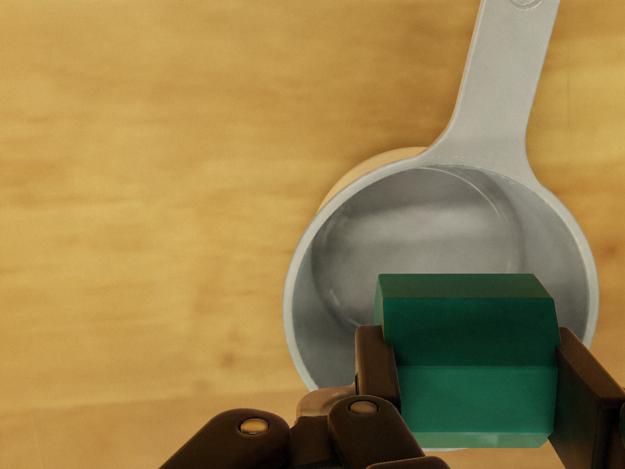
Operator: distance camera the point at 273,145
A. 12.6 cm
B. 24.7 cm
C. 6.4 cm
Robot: B. 24.7 cm
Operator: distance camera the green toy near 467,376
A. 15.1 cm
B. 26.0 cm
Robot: A. 15.1 cm
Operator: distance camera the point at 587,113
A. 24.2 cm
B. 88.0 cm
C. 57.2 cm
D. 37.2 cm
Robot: A. 24.2 cm
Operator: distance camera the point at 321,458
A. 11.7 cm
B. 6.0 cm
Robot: A. 11.7 cm
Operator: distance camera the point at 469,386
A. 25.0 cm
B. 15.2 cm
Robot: B. 15.2 cm
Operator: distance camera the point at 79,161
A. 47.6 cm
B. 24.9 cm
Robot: B. 24.9 cm
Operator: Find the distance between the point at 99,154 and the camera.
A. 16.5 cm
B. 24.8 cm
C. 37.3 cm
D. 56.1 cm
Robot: B. 24.8 cm
